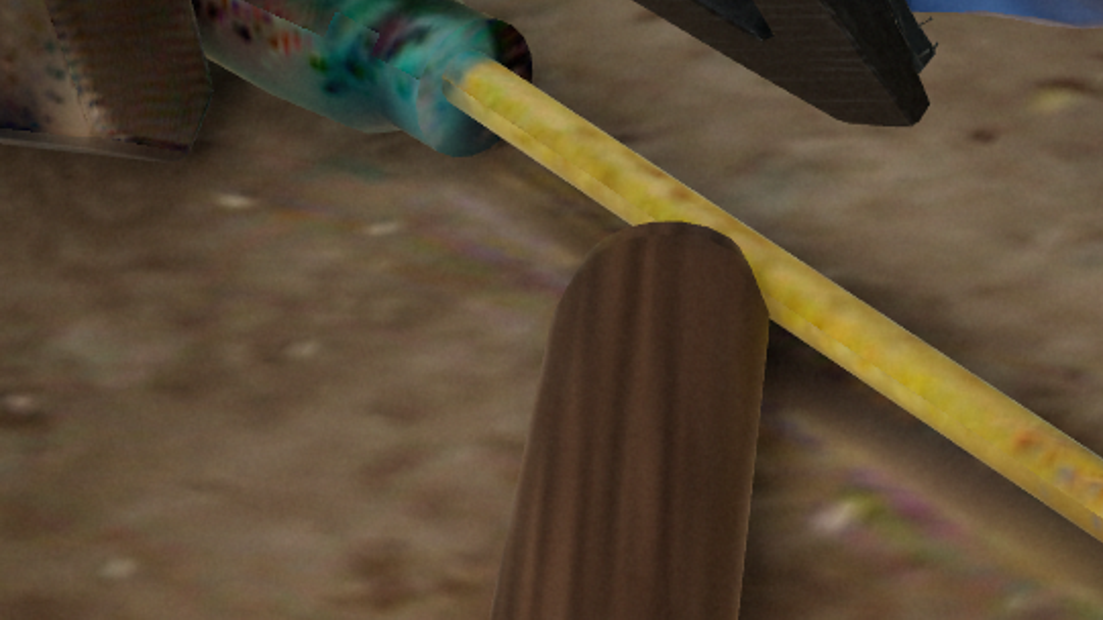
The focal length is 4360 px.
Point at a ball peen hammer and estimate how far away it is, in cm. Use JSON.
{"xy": [643, 498], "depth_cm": 70.2}
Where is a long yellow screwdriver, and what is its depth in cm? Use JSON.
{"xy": [378, 66], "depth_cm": 84.5}
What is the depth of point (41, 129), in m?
0.833
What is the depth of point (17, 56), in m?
0.826
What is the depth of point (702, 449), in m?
0.718
